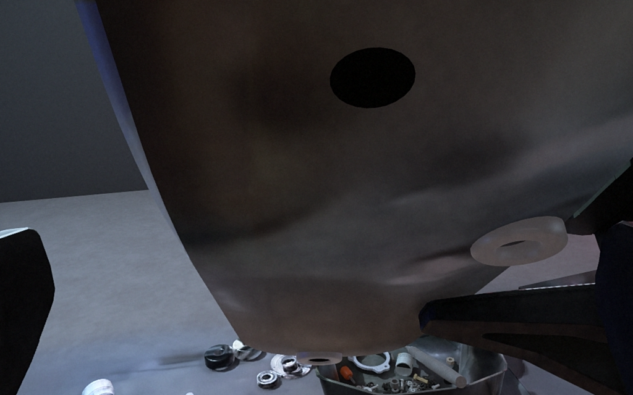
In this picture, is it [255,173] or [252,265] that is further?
[252,265]

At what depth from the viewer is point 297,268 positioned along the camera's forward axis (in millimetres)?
100

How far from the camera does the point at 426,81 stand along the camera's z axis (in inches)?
2.06

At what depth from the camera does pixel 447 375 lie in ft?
3.252

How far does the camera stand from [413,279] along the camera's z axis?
0.347 ft

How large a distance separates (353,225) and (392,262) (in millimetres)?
19

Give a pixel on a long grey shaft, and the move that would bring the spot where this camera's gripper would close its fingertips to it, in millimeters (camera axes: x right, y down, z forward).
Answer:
(431, 364), offset (257, 365, 1010)

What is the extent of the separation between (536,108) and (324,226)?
39mm

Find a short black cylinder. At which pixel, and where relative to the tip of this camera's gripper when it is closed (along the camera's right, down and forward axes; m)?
(217, 357), offset (-0.266, 0.418, 1.220)

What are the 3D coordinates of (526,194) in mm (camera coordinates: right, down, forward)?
(32, 0, 75)

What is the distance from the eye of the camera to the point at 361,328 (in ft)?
0.464

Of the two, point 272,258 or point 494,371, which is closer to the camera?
point 272,258

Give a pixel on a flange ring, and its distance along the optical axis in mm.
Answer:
(353, 358), 1283 mm

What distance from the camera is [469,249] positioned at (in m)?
0.092

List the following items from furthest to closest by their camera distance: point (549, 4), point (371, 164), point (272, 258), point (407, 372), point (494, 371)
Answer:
point (407, 372), point (494, 371), point (272, 258), point (371, 164), point (549, 4)

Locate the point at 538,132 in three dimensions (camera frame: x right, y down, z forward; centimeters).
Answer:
(2.7, -0.8, 6.0)

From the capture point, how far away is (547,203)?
79mm

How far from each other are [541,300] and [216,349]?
1.327 metres

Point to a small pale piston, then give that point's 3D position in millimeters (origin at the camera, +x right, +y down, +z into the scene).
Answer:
(407, 370), at (234, 447, 1262)

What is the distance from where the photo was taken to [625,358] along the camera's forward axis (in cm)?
7.4

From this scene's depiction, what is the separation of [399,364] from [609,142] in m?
1.276
